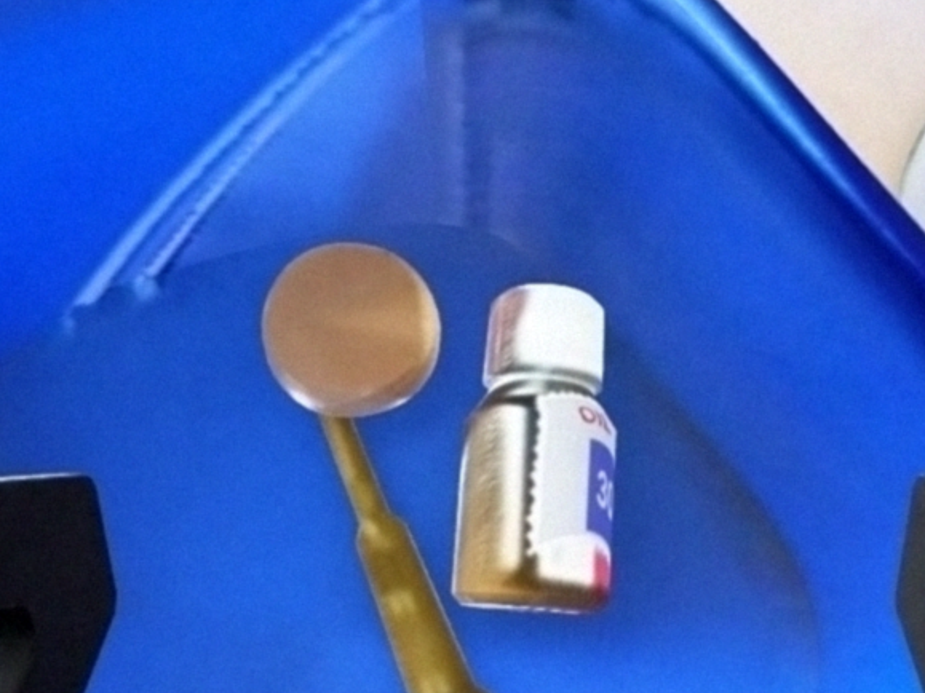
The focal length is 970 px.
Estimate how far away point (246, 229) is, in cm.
22.7
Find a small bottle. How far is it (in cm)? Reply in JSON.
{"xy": [543, 491], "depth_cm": 19.7}
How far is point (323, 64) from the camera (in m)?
0.182
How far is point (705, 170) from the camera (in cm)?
16.2
